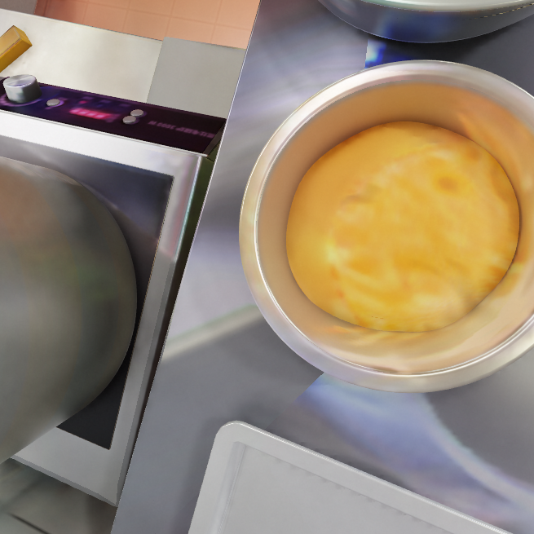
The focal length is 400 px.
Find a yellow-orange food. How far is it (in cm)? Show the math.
Position in the image: (420, 223)
Edge pixels: (291, 204), (516, 249)
Size in pixels = sqrt((516 - 291)^2 + (249 - 204)^2) = 229 px
Actual size: about 15.2 cm
Depth = focal length * actual size / size in pixels = 400 * 15.2 / 229 = 26.6 cm
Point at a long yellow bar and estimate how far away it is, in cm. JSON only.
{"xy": [16, 46], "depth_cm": 66.4}
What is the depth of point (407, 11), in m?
0.240
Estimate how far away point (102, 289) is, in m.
0.364
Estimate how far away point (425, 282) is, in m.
0.282
